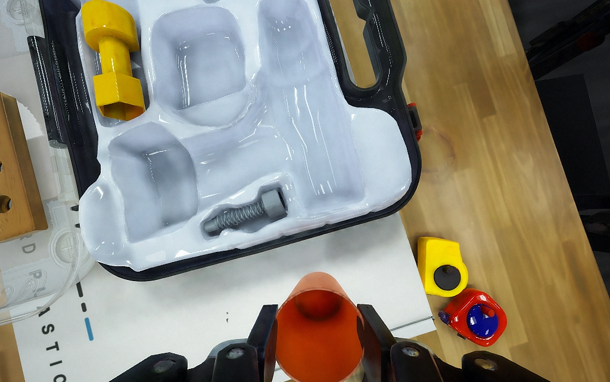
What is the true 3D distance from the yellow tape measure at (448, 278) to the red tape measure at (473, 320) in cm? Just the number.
5.7
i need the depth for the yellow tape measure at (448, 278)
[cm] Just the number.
28.6
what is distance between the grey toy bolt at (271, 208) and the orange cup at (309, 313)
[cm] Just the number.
7.1
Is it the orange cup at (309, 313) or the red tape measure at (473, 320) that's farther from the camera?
red tape measure
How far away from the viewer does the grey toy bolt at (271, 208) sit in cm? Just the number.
15.2
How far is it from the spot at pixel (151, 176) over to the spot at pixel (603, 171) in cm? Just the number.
123.5
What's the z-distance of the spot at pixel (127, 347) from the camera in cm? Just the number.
19.9
